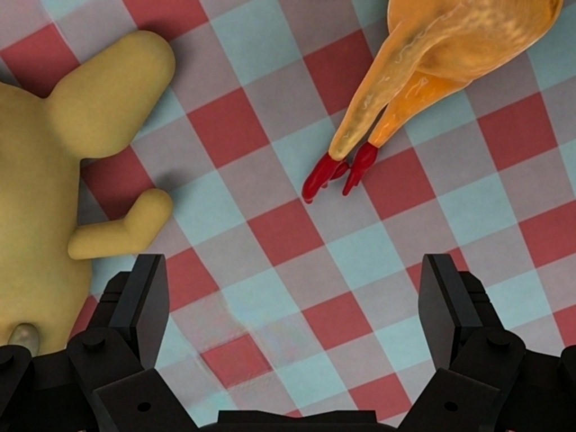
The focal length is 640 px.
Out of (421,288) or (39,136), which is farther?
(39,136)

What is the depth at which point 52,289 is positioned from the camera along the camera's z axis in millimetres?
364

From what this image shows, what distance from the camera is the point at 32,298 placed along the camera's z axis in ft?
1.175

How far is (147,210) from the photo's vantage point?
0.378 m

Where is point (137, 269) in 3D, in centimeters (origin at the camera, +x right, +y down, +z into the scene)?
(-4.0, 1.4, 17.2)

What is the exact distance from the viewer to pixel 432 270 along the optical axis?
0.567 ft

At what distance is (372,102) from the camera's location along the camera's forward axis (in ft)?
1.104

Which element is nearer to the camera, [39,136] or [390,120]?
[39,136]

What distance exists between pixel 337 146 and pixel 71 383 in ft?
0.799

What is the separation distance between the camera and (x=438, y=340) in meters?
0.166

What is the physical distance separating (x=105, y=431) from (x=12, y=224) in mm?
233

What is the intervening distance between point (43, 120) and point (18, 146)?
0.077 ft

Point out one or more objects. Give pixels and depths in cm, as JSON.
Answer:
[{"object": "orange rubber chicken", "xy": [460, 38], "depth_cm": 32.0}]

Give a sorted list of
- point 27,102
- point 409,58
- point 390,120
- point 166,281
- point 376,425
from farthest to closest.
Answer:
point 390,120 → point 27,102 → point 409,58 → point 166,281 → point 376,425

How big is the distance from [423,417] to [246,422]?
3.4 cm

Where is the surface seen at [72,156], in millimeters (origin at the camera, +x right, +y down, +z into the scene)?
(-118, -33, 351)

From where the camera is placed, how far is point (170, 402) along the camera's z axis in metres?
0.119

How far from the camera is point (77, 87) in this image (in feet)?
1.108
